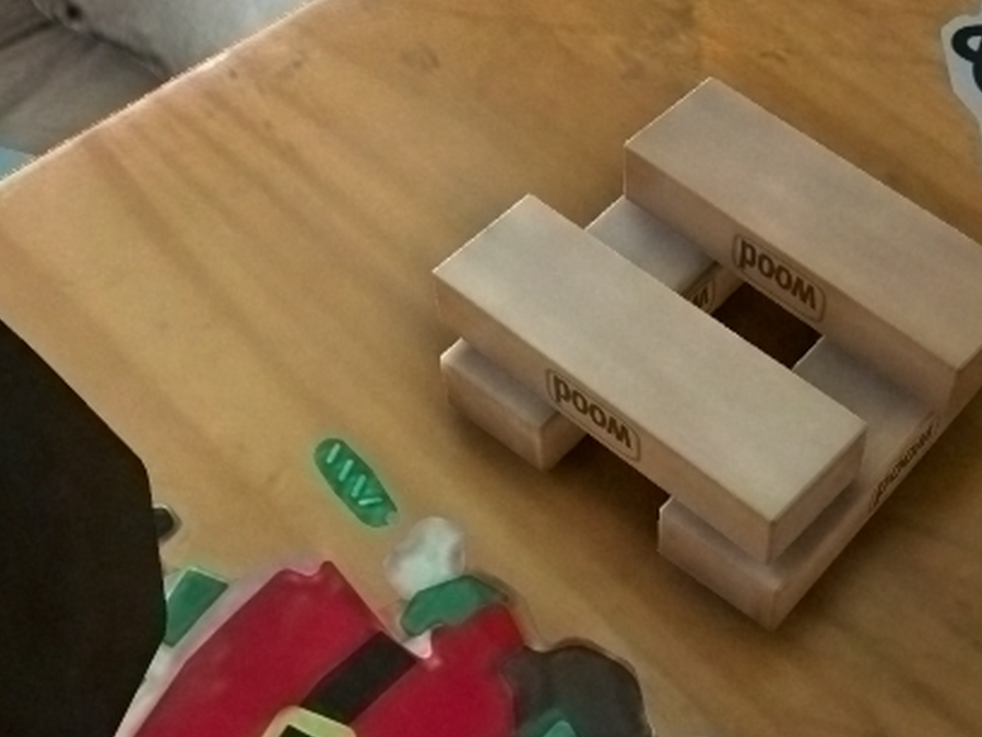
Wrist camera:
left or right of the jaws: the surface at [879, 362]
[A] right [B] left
A
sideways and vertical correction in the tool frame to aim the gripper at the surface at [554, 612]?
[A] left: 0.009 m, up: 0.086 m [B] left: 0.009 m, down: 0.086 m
B
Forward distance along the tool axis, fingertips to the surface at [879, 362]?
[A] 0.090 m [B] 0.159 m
B
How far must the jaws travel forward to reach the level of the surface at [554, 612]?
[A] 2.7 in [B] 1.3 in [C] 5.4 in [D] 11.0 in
C
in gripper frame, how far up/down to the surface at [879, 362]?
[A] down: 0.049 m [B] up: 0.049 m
A
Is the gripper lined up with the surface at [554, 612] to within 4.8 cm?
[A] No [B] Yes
A
